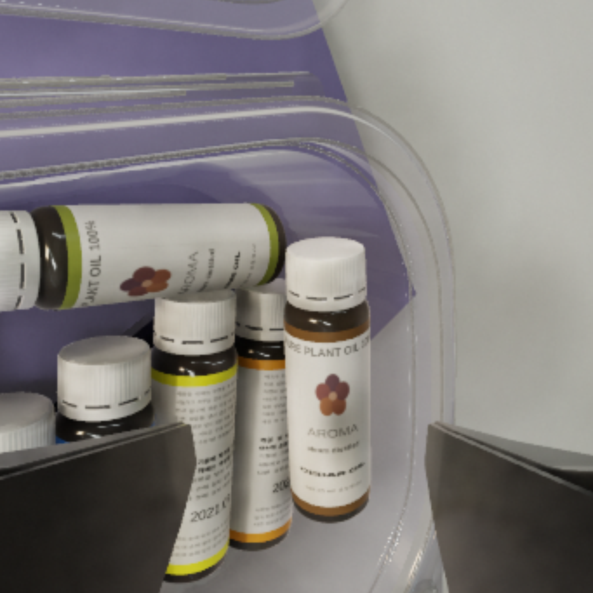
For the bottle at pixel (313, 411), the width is 2.3 cm.
